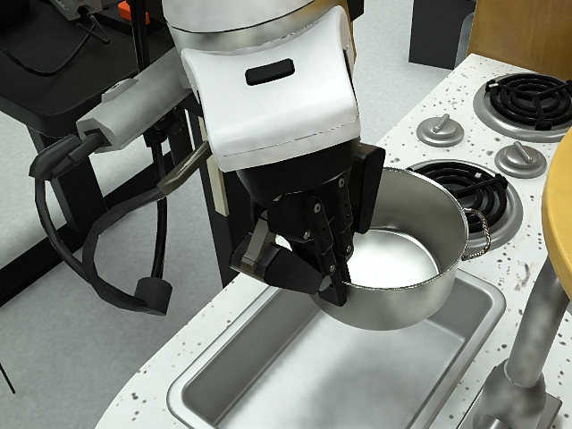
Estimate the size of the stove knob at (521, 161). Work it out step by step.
True span ≈ 5.2 cm
Edge pixels: (498, 151), (544, 172)
Span in the image = sqrt((544 - 498)^2 + (172 - 151)^2) = 51 px
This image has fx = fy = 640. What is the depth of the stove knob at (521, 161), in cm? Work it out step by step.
Distance from the camera = focal length * true span / span in the image = 640 * 5.2 / 51 = 65.3 cm
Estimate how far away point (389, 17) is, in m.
2.197
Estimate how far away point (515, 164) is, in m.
0.653
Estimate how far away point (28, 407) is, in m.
1.141
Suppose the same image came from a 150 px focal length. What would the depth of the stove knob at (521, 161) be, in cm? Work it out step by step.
Distance from the camera = focal length * true span / span in the image = 150 * 5.2 / 51 = 15.3 cm
